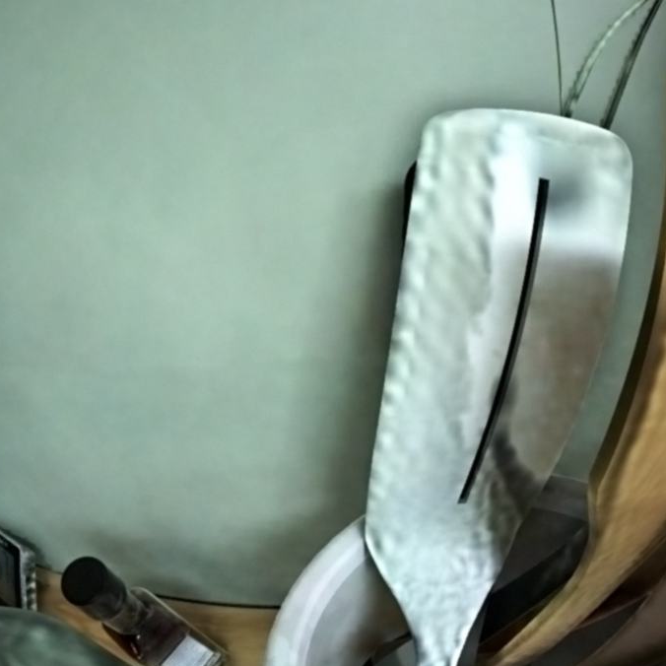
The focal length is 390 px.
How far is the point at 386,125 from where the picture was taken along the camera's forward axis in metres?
0.095

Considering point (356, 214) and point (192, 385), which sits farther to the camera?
point (192, 385)

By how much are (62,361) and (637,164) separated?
0.234 metres

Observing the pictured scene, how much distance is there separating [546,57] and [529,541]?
0.182m

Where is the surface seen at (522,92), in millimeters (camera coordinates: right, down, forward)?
(56, -70, 88)

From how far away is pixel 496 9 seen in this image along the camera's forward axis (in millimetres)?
75

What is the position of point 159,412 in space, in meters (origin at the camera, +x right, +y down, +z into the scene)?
(-0.071, 0.033, 0.146)

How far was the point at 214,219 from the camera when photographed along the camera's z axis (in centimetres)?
10.8

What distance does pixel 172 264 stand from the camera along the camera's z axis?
0.115m

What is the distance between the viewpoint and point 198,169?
100 mm

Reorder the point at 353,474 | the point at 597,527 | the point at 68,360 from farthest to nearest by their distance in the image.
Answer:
the point at 353,474 → the point at 68,360 → the point at 597,527

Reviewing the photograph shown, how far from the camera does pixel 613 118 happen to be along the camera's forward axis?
0.086m

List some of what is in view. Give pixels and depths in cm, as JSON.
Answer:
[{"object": "silver spatula", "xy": [497, 197], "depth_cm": 8.0}, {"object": "small dark bottle", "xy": [183, 642], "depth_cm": 15.5}, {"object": "small rectangular gadget", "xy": [5, 569], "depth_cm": 19.4}]

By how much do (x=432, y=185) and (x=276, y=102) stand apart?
0.049 meters

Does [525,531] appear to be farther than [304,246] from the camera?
Yes

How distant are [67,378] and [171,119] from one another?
116 millimetres

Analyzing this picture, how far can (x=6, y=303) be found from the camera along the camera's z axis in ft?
0.394

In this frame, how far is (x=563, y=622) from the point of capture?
8.2 cm
